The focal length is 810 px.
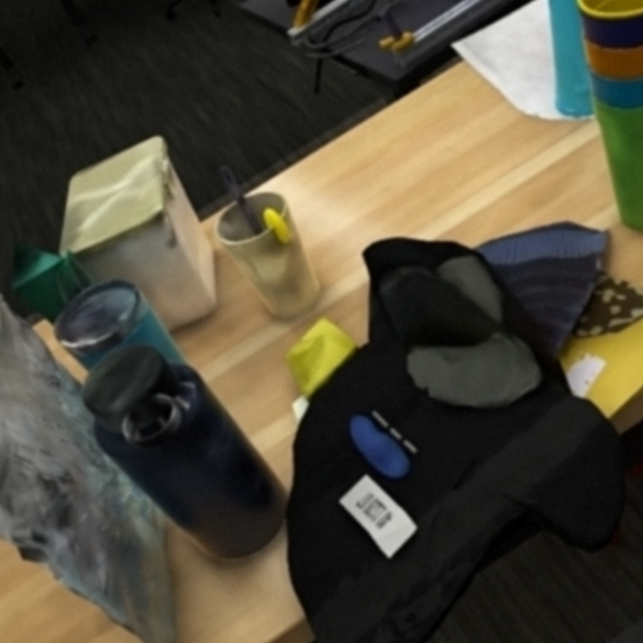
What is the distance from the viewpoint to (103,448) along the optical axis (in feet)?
1.952

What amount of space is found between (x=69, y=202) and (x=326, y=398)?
39.5cm

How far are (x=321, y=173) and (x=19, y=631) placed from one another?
0.643 m

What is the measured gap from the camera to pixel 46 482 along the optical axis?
1.898 ft

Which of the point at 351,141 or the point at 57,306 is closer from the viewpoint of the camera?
the point at 57,306

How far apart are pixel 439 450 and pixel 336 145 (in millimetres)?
576

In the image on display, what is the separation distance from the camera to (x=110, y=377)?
23.21 inches

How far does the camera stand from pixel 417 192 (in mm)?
961

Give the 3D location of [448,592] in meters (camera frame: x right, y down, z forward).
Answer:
(0.092, 0.196, 0.573)

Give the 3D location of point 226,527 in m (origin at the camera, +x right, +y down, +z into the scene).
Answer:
(-0.077, 0.167, 0.650)

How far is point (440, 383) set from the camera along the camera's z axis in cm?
68.0

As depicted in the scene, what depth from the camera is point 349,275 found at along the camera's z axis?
2.959 ft

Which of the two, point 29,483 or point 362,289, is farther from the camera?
point 362,289

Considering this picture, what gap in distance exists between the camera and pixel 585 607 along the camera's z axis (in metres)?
1.565

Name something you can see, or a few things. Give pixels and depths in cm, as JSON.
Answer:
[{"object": "translucent bag", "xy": [38, 473], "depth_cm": 57.2}]

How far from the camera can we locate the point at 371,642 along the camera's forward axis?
0.568 m

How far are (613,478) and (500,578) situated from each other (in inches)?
46.65

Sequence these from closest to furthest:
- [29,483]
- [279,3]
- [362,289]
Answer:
[29,483] < [362,289] < [279,3]
